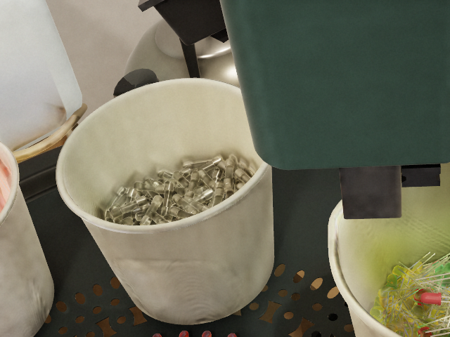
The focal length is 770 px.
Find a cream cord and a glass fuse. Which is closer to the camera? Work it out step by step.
Cream cord: pixel (59, 133), depth: about 70.4 cm
Glass fuse: pixel (115, 213), depth: about 40.9 cm
Compare the depths: 40.9 < 70.4
Closer to the camera: glass fuse
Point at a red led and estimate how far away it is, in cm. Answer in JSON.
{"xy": [438, 296], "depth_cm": 33.8}
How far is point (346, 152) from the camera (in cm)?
14.1
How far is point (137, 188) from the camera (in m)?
0.430
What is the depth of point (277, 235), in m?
0.435
